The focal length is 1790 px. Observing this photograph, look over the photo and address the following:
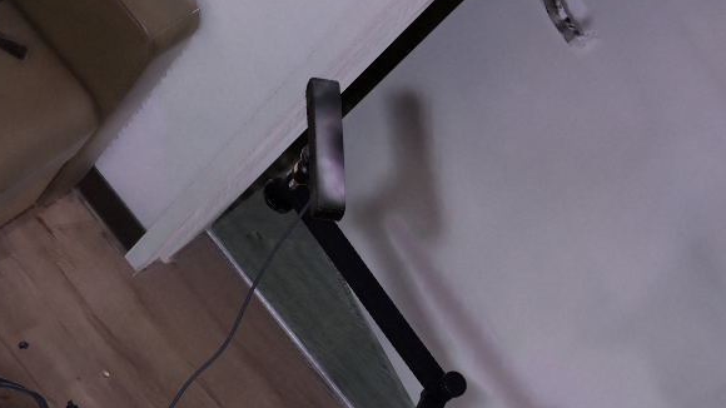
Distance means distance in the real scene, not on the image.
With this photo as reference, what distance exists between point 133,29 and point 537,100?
65.6 cm

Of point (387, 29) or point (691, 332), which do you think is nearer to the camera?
point (387, 29)

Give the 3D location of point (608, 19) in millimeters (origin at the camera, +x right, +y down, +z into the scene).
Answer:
(365, -274, 2681)

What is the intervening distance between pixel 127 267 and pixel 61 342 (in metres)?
0.201

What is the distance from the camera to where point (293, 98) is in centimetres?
270.2

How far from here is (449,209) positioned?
3130 mm

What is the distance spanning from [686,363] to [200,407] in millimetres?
909

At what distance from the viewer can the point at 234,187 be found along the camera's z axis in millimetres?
3034

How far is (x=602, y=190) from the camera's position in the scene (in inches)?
110.92

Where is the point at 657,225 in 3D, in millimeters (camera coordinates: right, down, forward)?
(446, 33, 2750)

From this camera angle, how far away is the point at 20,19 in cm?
284.5

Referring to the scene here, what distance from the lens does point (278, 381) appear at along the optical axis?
3.328 m

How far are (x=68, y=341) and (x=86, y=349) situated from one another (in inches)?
1.47

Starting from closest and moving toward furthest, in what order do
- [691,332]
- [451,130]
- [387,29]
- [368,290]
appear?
1. [368,290]
2. [387,29]
3. [691,332]
4. [451,130]

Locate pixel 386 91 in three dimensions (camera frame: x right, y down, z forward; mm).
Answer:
(41, -197, 3157)

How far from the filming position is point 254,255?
3404 millimetres

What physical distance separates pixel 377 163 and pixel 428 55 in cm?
29.1

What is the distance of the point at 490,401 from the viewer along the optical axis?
10.592 ft

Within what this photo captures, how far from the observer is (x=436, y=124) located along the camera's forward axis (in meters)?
3.080

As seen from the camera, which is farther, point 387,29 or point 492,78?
point 492,78

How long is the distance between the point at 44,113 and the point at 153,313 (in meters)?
0.610

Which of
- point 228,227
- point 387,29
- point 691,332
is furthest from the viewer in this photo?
point 228,227

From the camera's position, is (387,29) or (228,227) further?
(228,227)
